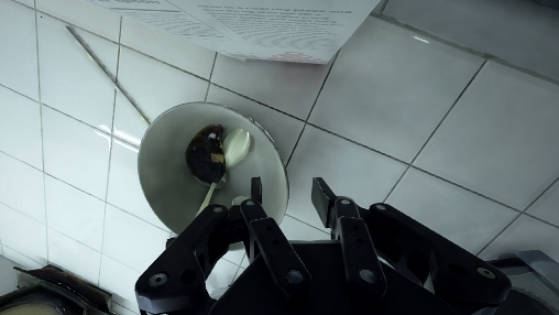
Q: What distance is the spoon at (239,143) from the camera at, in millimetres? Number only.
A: 233
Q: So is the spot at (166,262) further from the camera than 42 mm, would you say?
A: yep
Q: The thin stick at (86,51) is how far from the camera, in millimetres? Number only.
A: 222
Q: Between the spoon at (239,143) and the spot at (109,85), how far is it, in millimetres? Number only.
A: 174
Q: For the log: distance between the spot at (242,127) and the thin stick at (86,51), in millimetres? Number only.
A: 200
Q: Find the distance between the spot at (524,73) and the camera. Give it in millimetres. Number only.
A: 194
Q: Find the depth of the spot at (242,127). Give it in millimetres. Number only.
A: 224
